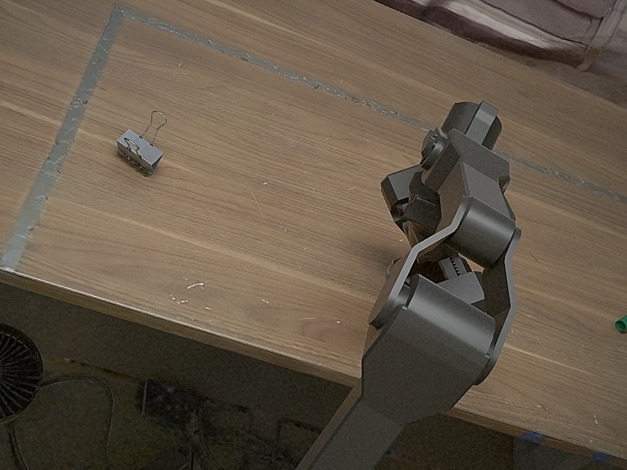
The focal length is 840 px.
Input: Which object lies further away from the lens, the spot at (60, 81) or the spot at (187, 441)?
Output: the spot at (187, 441)
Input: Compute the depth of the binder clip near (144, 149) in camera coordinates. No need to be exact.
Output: approximately 1.0m
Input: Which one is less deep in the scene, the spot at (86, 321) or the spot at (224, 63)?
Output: the spot at (224, 63)
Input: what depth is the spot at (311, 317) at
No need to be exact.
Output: approximately 1.0m
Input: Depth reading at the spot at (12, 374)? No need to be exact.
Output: approximately 1.6m
